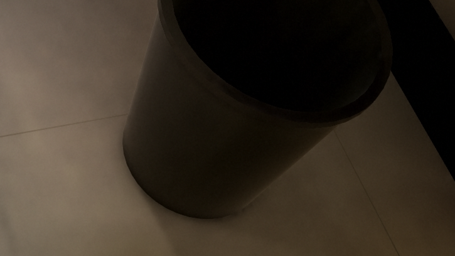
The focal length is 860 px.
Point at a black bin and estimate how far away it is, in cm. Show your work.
Pixel: (198, 107)
Edge pixels: (145, 51), (370, 105)
Apparent span = sqrt((370 - 145)^2 + (105 - 51)^2) = 231 px
Actual span: about 23.3 cm
Distance from the camera = focal length * actual span / apparent span = 860 * 23.3 / 231 = 86.7 cm
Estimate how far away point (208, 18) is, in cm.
103.3
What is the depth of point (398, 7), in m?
1.219
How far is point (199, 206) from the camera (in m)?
1.009
